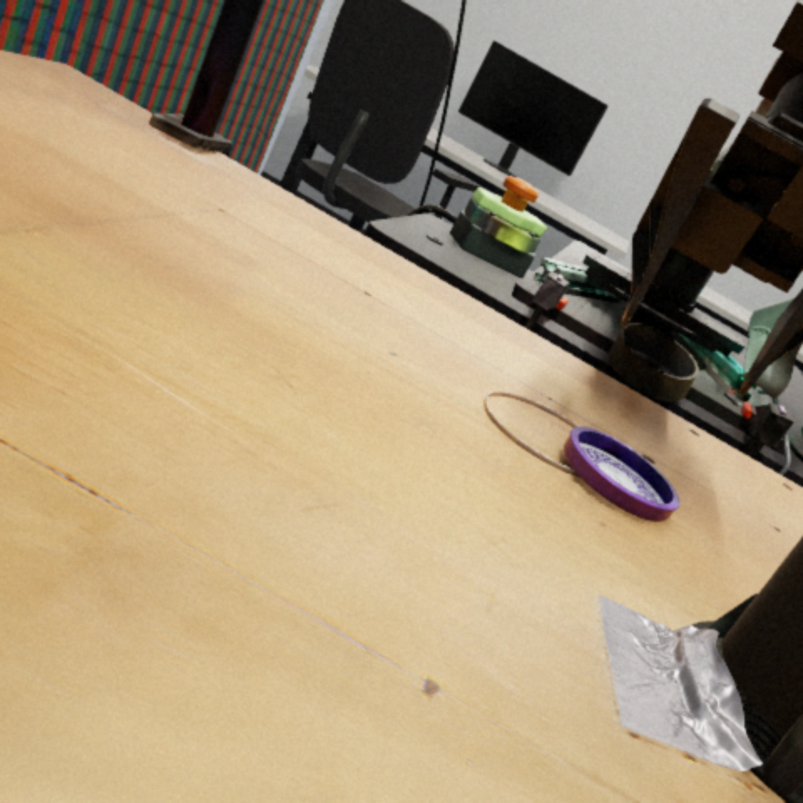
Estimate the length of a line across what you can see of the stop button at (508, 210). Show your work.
True size ≈ 9.6 cm
Edges: (484, 260), (524, 181)
Apparent size = √((524 − 484)² + (260 − 181)²) = 89 px
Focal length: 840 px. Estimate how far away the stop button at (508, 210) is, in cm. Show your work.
Distance = focal length × true size / apparent size = 840 × 9.6 / 89 = 90.6 cm
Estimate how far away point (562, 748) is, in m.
0.224
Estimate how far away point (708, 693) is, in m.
0.279
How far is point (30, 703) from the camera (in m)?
0.157
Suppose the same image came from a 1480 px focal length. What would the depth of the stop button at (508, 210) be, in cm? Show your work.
Distance = focal length × true size / apparent size = 1480 × 9.6 / 89 = 159.6 cm
